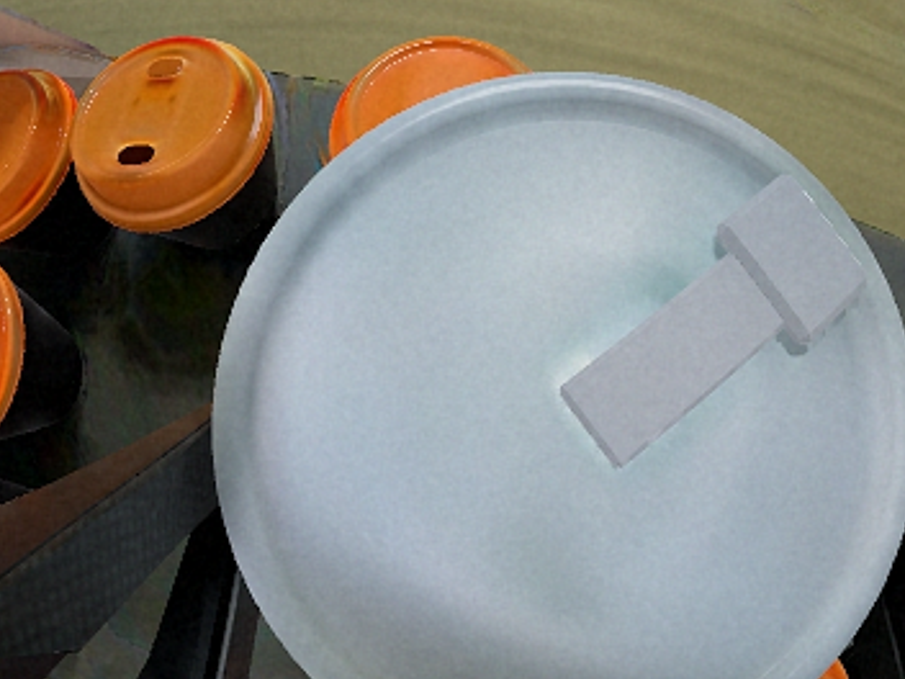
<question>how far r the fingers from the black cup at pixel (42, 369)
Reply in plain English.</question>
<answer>Distance from the fingertips to the black cup at pixel (42, 369): 25.2 cm.</answer>
